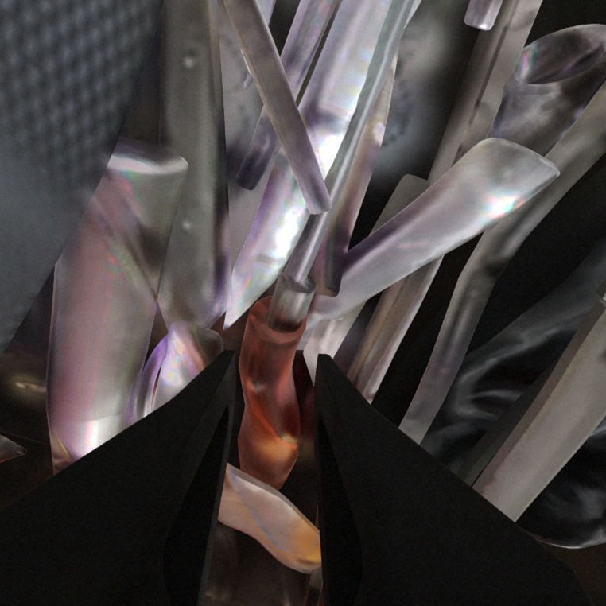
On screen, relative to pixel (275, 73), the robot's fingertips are lower.
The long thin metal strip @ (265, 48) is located 76 mm from the end effector's fingertips.
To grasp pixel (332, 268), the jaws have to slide right.
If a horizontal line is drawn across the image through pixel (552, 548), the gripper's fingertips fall above it.
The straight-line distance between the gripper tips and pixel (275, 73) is 72 mm.
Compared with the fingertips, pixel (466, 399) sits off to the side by 68 mm right.
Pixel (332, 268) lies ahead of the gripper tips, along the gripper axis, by 10 mm.
